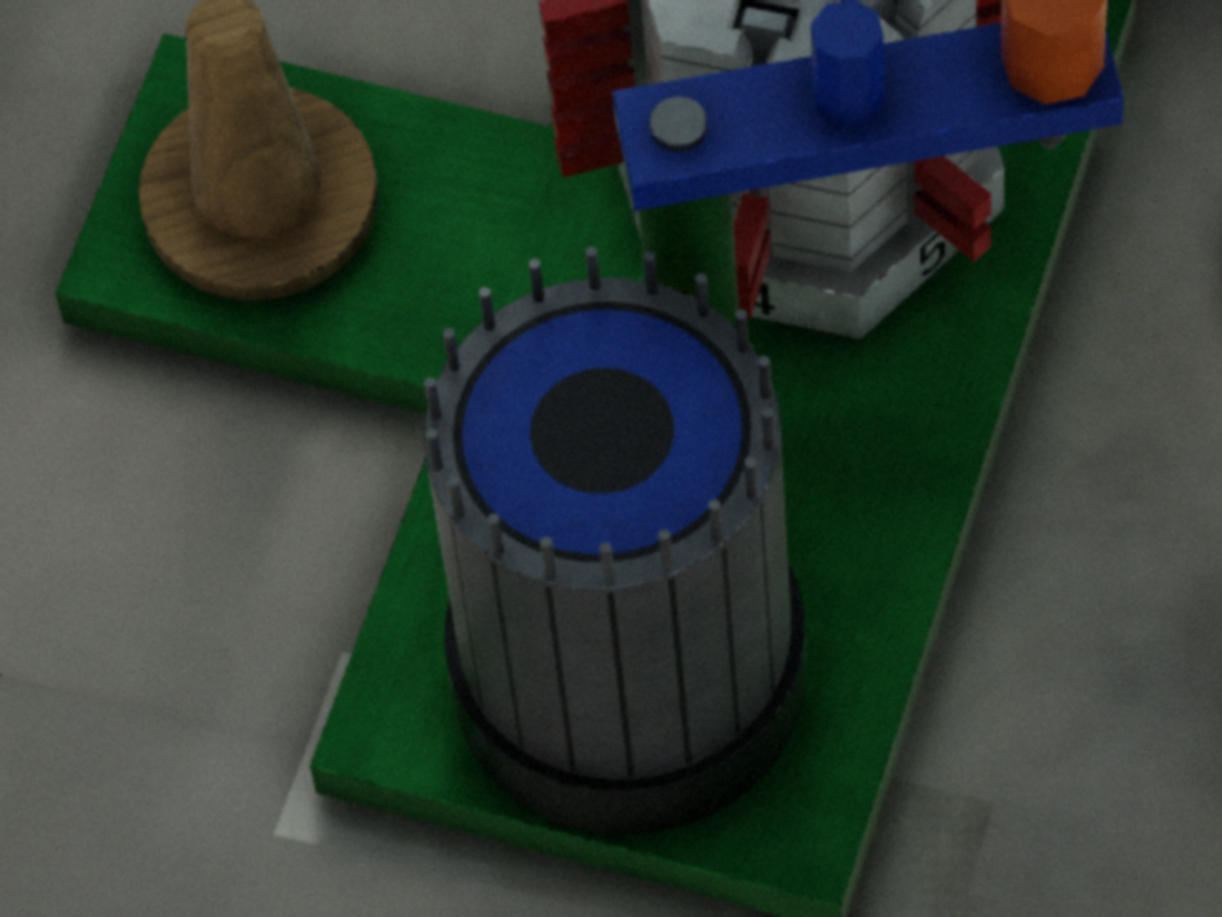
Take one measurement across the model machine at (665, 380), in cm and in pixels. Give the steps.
Real span ~ 22.3 cm
Edge pixels: (82, 226), (990, 467)
Apparent span = sqrt((990 - 82)**2 + (467 - 226)**2) = 939 px
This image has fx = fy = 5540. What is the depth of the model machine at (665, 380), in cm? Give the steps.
Distance from the camera = focal length * real span / apparent span = 5540 * 22.3 / 939 = 131.6 cm
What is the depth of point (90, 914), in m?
1.239
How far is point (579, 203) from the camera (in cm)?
130.8
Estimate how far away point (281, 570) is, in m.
1.279
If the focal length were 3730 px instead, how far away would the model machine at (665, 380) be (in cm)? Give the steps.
Distance from the camera = focal length * real span / apparent span = 3730 * 22.3 / 939 = 88.6 cm
